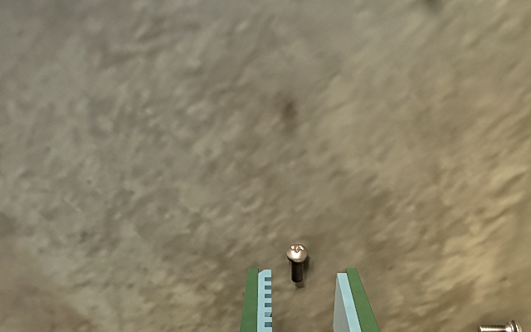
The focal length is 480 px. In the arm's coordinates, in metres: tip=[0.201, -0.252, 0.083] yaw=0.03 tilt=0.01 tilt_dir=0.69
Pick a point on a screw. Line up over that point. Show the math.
Screw: pixel (296, 257)
Going straight down, the gripper lands at: (296, 261)
Error right in the image ≈ 0.000 m
Error up in the image ≈ 0.002 m
Image right, in the arm's axes = (cos(yaw), sin(yaw)) = (cos(0.03), sin(0.03)) = (1.000, 0.030)
Image up, in the arm's axes = (-sin(yaw), cos(yaw)) = (-0.030, 1.000)
Move = error right × image right + error up × image up = 0.000 × (1.000, 0.030) + 0.002 × (-0.030, 1.000) = (0.000, 0.002) m
Target = tip + move = (0.201, -0.252) + (0.000, 0.002) = (0.201, -0.250) m
Distance to move = √(0.000² + 0.002²) = 0.002 m
Lined up already (within 0.02 m)? 0.002 < 0.02, so yes
